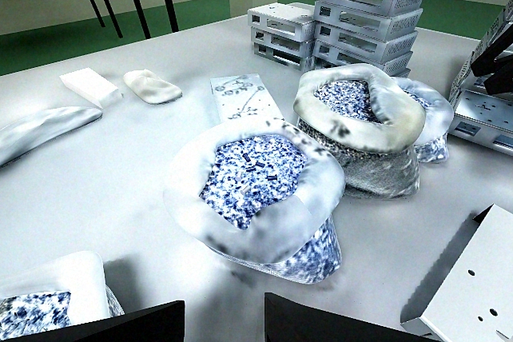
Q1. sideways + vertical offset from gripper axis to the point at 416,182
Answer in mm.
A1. right: 172 millimetres, then up: 47 millimetres

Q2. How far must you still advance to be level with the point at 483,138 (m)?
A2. ~0.194 metres

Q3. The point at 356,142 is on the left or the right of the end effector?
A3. right

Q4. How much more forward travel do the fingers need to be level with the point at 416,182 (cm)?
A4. ~13.8 centimetres

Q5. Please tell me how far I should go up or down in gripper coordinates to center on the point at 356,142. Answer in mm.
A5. up: 79 millimetres

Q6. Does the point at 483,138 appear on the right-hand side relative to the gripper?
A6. yes

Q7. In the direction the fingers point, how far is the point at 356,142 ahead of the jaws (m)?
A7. ~0.090 metres

